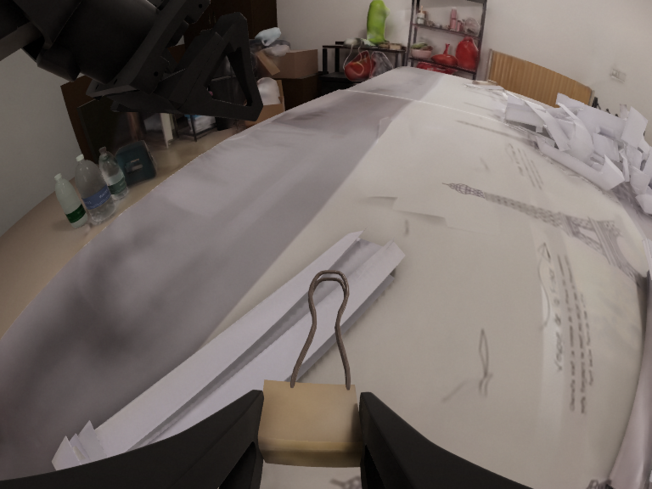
deeper of the gold binder clip seen at column 328, row 429 and the spot at column 109, row 36: the spot at column 109, row 36
the large water bottle seen at column 96, row 199 camera range: 1.383 m
camera range to the spot at column 139, row 29: 0.095 m
the spot at column 372, row 303 z distance from camera: 0.182 m
distance to the spot at column 197, row 373 minus distance to the spot at column 326, row 385: 0.054 m
